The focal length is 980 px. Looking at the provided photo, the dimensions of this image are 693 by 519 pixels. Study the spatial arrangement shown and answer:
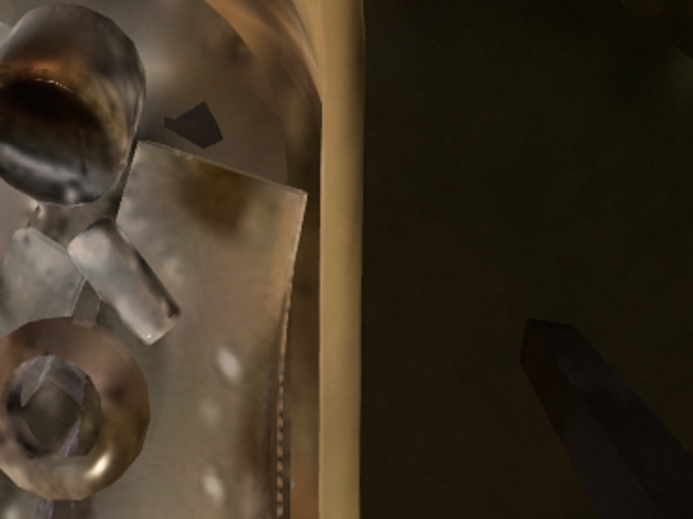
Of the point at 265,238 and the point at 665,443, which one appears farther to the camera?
the point at 665,443

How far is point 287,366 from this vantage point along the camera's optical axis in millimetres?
123

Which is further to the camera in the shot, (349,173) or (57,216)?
(57,216)

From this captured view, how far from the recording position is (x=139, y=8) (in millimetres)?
122

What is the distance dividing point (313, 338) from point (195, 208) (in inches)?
1.65

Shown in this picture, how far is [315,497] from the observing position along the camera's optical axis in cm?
14.8

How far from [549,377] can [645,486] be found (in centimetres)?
28.9

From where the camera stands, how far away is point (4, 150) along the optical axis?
4.13 inches

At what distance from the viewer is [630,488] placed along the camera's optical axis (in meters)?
0.482

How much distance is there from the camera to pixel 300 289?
148mm

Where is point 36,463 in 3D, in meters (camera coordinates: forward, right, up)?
(0.112, -0.036, -0.024)

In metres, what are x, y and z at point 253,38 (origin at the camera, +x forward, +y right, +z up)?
(0.147, -0.014, 0.033)

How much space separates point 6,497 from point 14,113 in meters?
0.048

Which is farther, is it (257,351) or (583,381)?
(583,381)

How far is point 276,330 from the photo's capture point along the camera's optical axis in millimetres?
113

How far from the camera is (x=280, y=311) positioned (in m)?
0.113

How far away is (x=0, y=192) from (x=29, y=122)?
0.097 ft
